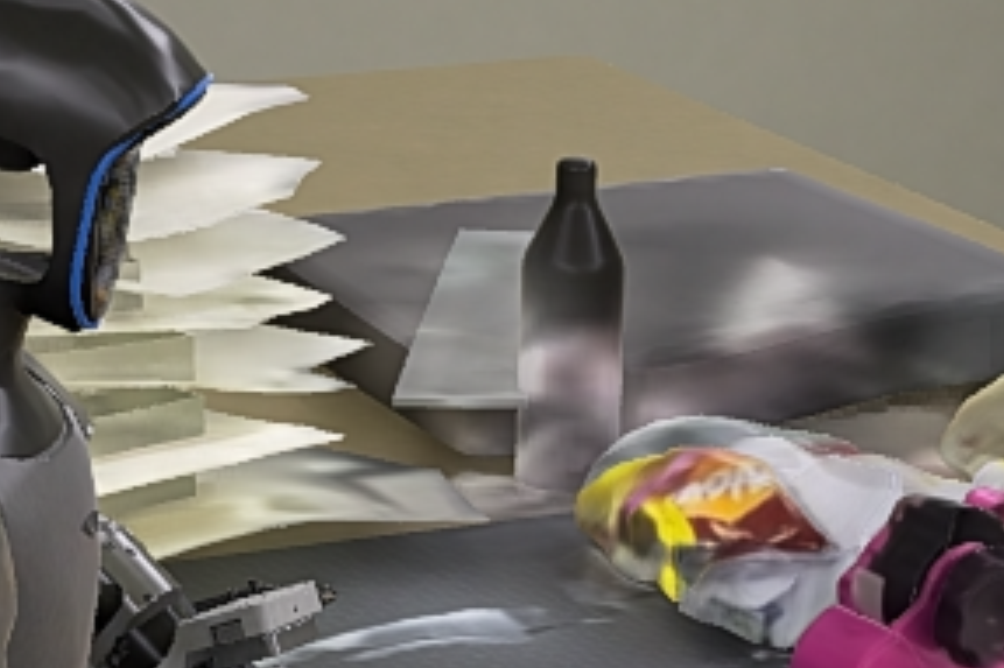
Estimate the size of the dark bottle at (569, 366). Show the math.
Real size ≈ 21.4 cm
Edges: (565, 492), (577, 157)
Size in pixels = √((577 − 565)² + (492 − 157)²) = 335 px
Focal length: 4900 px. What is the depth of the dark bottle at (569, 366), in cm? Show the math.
Distance from the camera = focal length × real size / size in pixels = 4900 × 21.4 / 335 = 313.0 cm
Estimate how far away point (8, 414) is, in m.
2.120
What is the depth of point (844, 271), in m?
3.397
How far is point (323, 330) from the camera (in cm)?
336.7
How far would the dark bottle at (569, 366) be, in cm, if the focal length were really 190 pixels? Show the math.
Distance from the camera = focal length × real size / size in pixels = 190 × 21.4 / 335 = 12.1 cm
